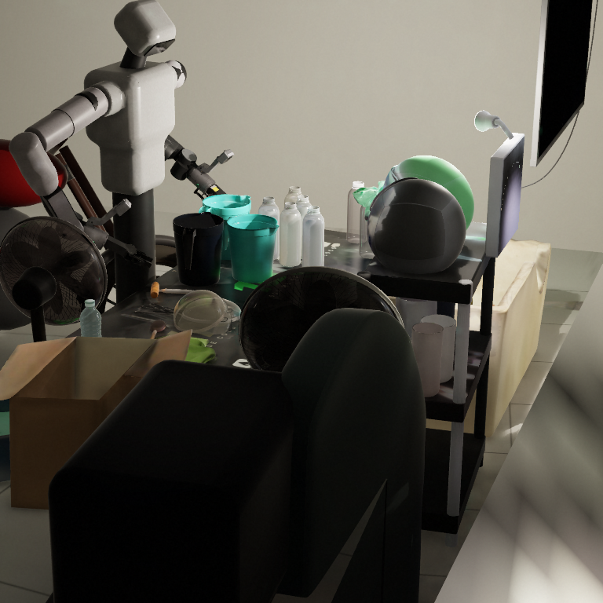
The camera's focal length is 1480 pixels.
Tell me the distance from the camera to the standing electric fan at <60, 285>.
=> 13.6 ft from the camera.
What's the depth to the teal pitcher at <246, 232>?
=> It's about 14.6 ft away.
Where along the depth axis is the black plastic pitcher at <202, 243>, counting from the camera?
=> That's 14.5 ft.
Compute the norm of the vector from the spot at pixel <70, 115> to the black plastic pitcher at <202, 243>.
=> It's about 1.8 ft.
